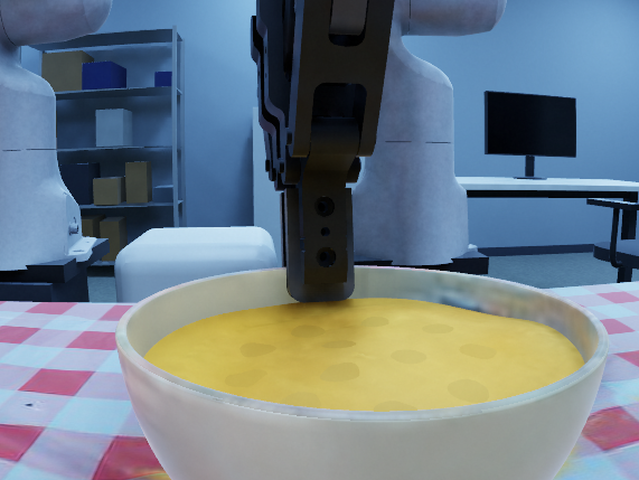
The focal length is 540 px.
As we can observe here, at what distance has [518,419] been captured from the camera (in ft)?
0.255

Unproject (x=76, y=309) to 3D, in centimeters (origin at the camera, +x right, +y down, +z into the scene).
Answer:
(-22.6, 6.6, 46.5)

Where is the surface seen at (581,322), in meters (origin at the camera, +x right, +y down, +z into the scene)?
(0.067, 0.021, 0.126)

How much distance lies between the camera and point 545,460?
0.086 metres

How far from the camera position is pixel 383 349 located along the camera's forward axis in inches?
5.36

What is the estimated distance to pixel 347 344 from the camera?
14.0cm

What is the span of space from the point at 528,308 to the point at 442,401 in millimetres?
59

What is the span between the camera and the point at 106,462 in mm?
223

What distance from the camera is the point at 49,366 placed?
329 millimetres

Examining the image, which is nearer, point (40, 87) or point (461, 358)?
point (461, 358)

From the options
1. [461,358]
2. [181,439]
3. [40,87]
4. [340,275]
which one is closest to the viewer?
[181,439]

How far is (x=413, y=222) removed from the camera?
0.609 meters

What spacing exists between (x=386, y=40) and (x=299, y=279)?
0.264ft

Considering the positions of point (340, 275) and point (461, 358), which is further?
point (340, 275)

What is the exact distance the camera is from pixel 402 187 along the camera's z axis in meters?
0.609

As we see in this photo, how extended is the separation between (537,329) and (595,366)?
5.0 centimetres

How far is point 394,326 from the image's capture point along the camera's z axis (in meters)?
0.155

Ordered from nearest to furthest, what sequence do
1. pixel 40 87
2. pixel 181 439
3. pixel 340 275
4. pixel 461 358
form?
1. pixel 181 439
2. pixel 461 358
3. pixel 340 275
4. pixel 40 87

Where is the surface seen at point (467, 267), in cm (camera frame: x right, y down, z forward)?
(17.6, 3.4, 62.4)

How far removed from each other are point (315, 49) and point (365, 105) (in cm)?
2.2

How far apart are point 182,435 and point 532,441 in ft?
0.193

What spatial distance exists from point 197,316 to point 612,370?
0.294 m
